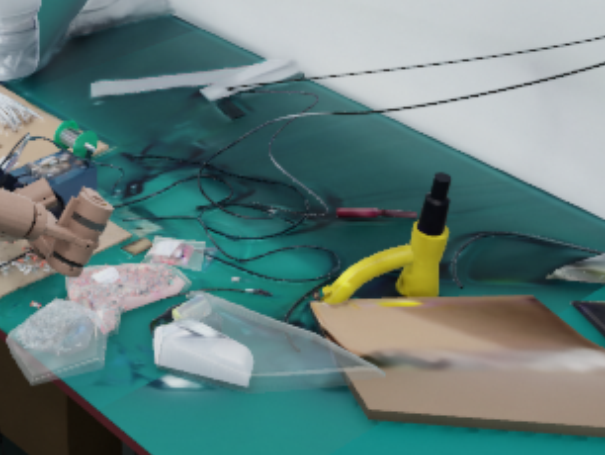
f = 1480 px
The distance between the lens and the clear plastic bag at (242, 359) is 2.77 m.
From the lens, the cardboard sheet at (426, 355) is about 2.85 m away.
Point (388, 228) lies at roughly 3.27 m from the camera.
